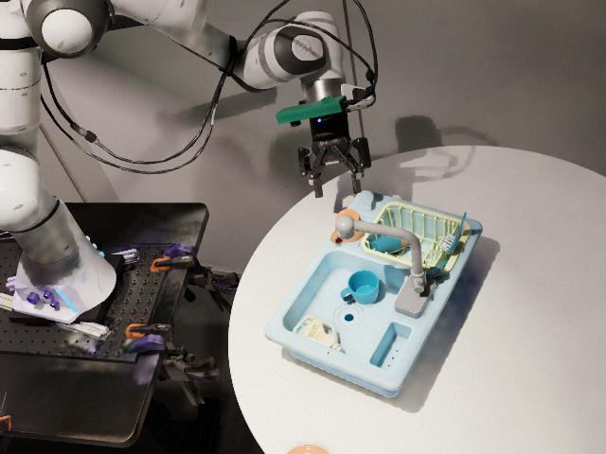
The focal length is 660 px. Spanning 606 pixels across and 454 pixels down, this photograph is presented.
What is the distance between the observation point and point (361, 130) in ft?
6.632

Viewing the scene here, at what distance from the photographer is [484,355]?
117.7cm

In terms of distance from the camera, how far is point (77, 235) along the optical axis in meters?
1.281

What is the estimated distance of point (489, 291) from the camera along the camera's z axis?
1.266 metres

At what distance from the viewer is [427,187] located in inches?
58.32

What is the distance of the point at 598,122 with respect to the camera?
1759 mm

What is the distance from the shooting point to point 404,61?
5.876ft

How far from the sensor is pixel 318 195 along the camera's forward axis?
4.248 ft

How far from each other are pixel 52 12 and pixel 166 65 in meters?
1.154

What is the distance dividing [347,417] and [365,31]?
1.054m

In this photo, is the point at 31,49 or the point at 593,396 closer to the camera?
the point at 31,49

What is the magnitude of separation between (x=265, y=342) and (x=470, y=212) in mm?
519

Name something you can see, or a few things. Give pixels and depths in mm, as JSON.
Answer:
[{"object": "blue toy cup", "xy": [361, 287], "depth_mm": 1276}, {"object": "blue toy sink", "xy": [392, 322], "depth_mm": 1143}, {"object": "yellow green dish rack", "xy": [446, 270], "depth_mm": 1188}]

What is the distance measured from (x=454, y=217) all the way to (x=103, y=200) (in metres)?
1.803

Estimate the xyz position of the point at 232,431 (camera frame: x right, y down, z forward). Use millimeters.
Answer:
(-251, 729, 2338)

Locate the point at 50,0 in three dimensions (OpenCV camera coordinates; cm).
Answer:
(-35.1, -31.6, 91.5)

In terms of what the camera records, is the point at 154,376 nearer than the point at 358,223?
No

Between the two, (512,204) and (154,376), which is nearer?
(154,376)
